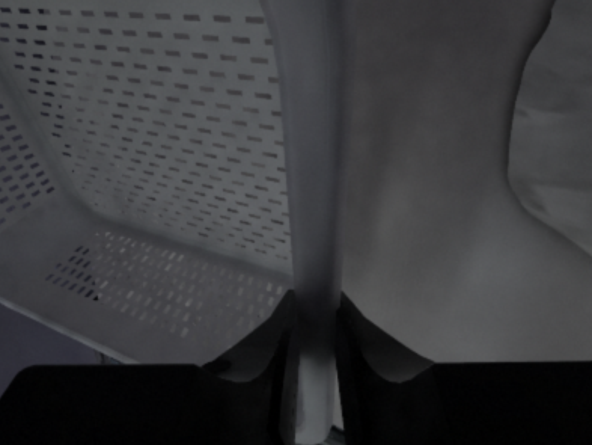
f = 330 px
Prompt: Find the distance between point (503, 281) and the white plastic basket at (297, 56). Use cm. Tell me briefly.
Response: Just about 25.8 cm.

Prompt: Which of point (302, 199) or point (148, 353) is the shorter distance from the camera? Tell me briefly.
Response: Point (302, 199), by the look of it.

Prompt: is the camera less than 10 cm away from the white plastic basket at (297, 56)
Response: Yes.

